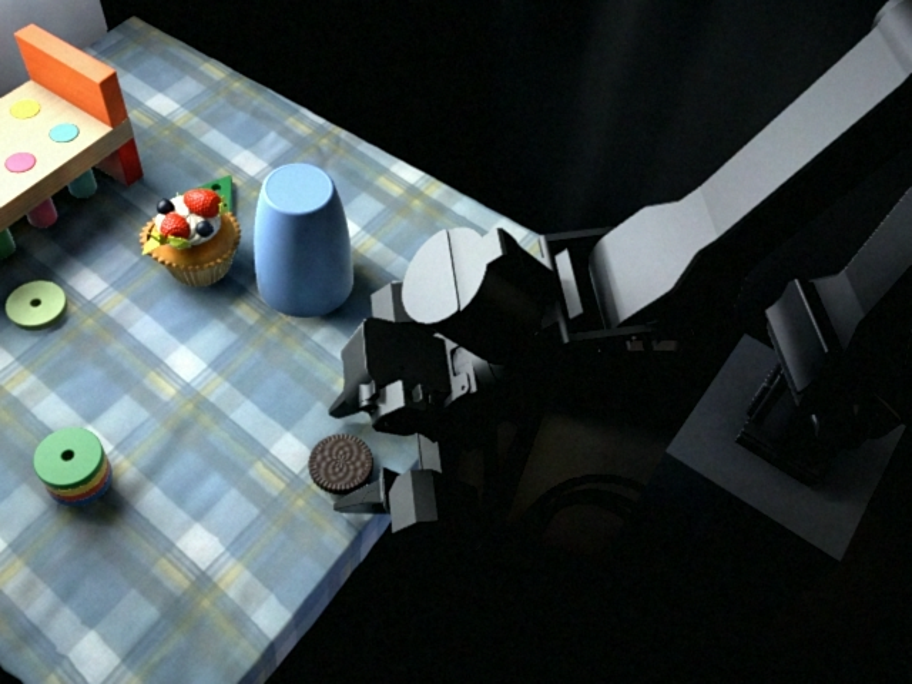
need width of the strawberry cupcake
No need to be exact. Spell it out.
Six centimetres.
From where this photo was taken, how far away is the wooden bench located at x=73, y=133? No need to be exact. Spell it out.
Seventy-two centimetres.
